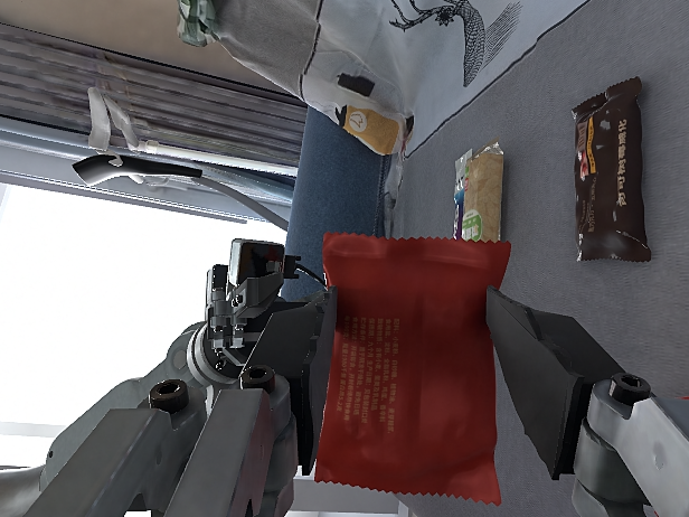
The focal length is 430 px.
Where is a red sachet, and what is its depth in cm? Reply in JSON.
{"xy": [441, 373], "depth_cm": 12.6}
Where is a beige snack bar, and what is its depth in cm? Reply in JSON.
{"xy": [479, 190], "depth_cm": 41.4}
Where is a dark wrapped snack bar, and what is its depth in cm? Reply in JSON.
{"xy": [620, 162], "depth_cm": 26.6}
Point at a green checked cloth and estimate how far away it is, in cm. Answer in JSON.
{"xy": [201, 9], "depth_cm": 70.4}
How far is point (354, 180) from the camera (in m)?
0.730
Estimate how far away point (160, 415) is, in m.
0.054
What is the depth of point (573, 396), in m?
0.071
